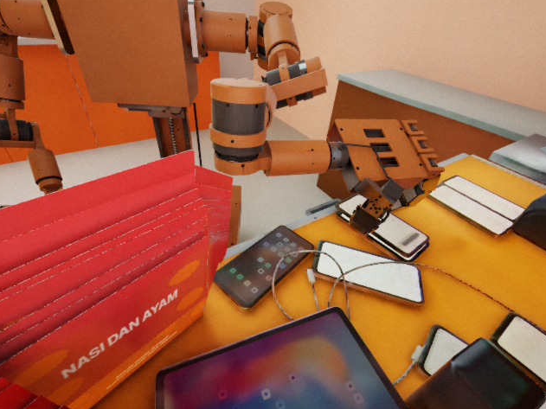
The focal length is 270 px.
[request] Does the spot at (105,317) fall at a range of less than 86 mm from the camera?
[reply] no
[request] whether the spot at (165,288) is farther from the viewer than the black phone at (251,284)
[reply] no
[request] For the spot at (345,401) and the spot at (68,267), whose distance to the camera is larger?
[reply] the spot at (345,401)
